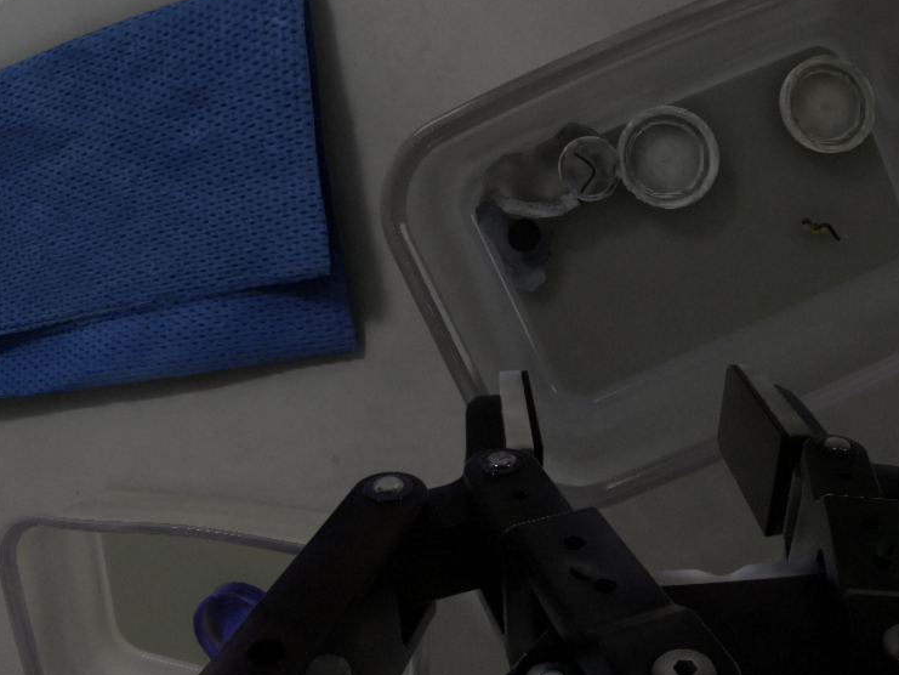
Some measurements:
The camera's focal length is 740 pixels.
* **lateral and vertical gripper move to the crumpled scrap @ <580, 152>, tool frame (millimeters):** 2 left; 47 up
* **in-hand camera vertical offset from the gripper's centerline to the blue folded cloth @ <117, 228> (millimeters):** 23 up
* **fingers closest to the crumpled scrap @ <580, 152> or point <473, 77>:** crumpled scrap @ <580, 152>
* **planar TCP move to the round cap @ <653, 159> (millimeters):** 23 right; 45 up
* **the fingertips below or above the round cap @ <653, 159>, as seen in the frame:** below
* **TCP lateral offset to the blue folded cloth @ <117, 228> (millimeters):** 168 left
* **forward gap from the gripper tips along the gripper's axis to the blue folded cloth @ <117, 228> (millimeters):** 104
